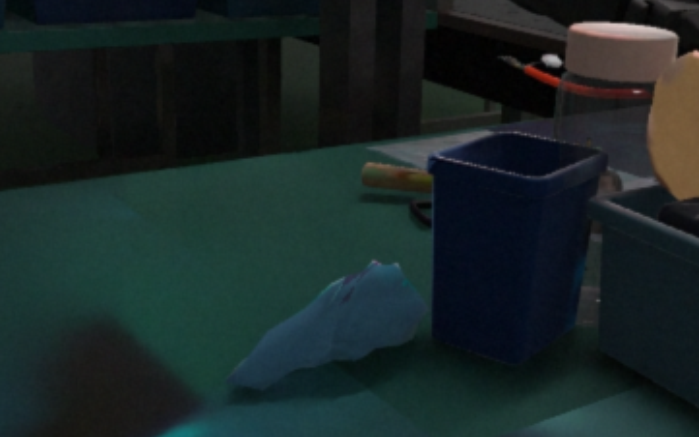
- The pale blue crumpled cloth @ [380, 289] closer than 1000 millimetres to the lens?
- Yes
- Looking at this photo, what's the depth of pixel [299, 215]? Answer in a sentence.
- It's roughly 806 millimetres from the lens.
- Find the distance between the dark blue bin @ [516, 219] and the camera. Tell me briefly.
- Close to 534 millimetres.
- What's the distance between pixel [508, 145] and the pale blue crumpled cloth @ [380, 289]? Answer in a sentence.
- The distance is about 140 millimetres.
